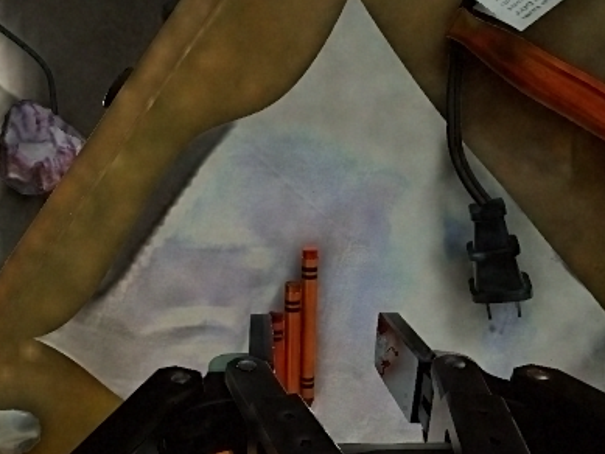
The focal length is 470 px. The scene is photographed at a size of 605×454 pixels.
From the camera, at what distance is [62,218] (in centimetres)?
21.9

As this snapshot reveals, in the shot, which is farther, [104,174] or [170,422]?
[104,174]

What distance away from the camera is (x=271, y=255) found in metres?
0.230

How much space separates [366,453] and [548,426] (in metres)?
0.061

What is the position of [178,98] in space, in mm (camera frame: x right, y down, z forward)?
(-56, -56, 212)

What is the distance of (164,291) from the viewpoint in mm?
227

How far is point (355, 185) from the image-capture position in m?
0.229

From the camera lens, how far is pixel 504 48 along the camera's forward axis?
0.214m

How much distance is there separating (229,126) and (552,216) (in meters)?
0.163

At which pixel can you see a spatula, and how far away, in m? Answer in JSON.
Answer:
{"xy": [504, 47], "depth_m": 0.214}

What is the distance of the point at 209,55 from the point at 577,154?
0.176 metres

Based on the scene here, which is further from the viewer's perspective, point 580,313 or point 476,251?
point 580,313

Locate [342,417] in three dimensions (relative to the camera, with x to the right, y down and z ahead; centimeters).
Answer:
(2.2, 10.7, 25.7)

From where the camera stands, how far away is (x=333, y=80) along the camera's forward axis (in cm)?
21.1

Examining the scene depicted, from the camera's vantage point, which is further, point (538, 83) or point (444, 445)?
point (538, 83)

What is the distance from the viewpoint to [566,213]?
250mm

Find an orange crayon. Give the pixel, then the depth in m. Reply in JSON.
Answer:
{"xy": [293, 367], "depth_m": 0.236}

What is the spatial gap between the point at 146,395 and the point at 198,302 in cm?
12.9

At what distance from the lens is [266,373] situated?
11.5cm
